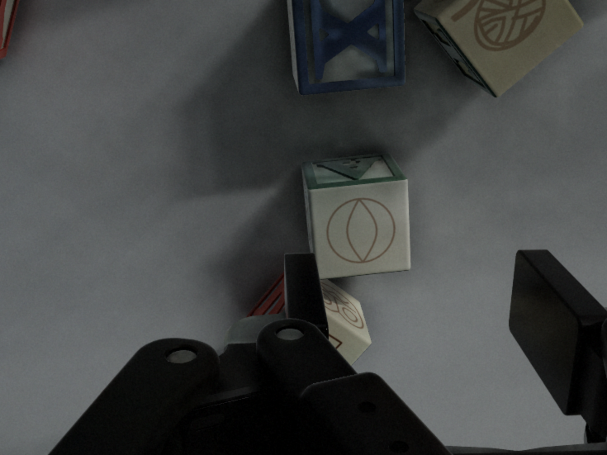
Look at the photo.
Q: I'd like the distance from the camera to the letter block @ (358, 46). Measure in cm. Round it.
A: It's about 20 cm away.
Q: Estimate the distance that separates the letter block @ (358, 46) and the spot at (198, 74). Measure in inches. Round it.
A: 2 in or so.
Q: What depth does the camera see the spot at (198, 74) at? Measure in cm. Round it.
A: That's 23 cm.
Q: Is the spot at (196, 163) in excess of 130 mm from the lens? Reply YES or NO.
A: YES
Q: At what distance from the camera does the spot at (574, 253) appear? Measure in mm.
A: 261 mm or so.
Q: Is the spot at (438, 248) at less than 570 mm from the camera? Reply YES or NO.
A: YES
